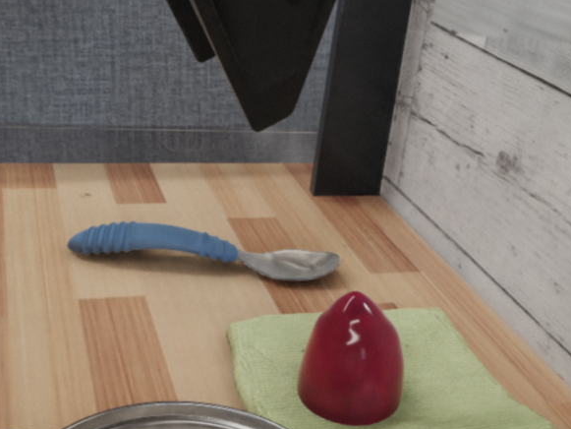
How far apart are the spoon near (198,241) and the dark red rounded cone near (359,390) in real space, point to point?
Roughly 14.7 cm in a straight line.
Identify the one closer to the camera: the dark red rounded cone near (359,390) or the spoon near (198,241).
It looks like the dark red rounded cone is nearer.
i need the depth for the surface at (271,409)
The surface at (271,409) sits about 33.1 cm away.
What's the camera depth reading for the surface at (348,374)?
It's 32.3 cm away.
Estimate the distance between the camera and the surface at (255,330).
38.2 cm.
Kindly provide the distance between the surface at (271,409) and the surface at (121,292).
Approximately 11.8 cm.
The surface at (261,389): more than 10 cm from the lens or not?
Yes.
